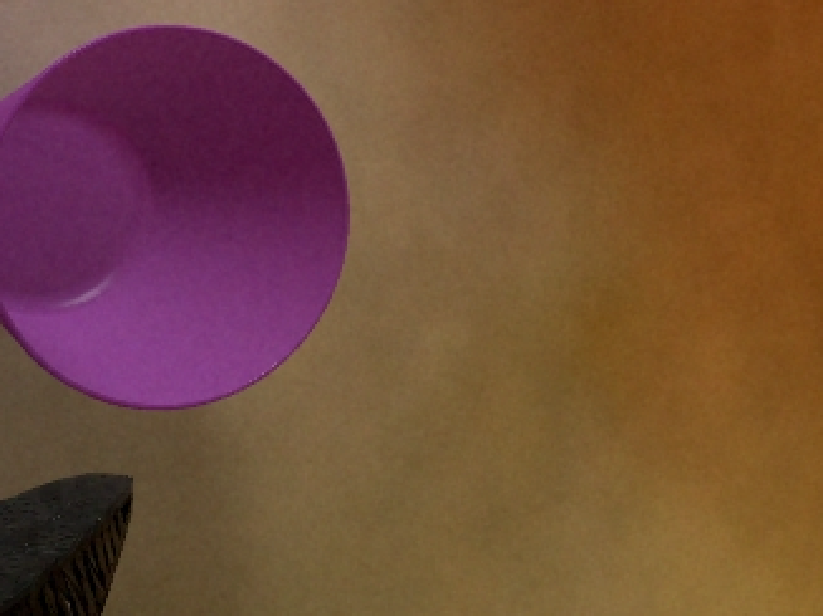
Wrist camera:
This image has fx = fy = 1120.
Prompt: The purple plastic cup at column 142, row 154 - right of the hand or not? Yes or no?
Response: No.

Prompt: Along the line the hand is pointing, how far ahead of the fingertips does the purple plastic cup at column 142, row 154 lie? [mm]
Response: 99 mm.

